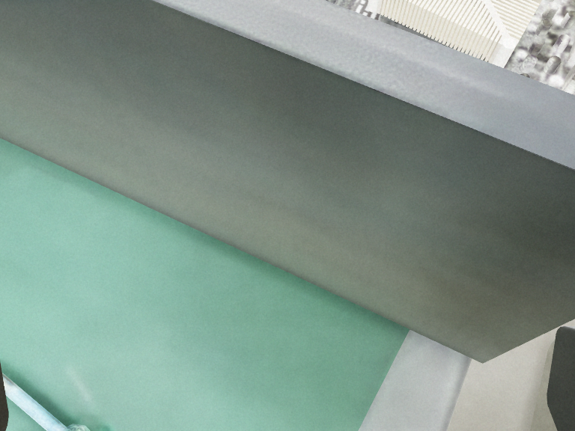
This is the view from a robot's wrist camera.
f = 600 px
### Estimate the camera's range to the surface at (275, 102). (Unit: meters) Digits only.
0.164

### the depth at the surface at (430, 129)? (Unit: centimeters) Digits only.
14.2

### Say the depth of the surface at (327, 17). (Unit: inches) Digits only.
5.8

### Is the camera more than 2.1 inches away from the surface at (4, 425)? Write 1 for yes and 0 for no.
1

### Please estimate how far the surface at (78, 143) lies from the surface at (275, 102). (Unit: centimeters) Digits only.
14.8

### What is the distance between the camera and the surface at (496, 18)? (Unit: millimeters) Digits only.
290

